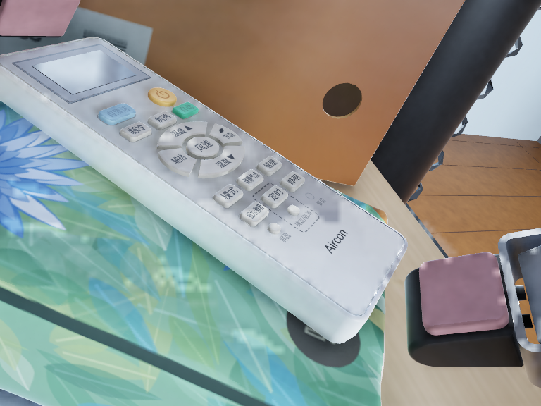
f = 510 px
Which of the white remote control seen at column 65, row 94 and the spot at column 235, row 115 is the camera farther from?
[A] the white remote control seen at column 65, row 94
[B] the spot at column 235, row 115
[B]
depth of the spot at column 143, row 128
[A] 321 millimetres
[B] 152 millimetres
[B]
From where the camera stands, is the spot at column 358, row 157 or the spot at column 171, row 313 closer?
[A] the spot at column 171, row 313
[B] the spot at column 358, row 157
[A]
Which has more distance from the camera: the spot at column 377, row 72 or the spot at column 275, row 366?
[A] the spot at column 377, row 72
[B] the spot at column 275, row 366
[A]
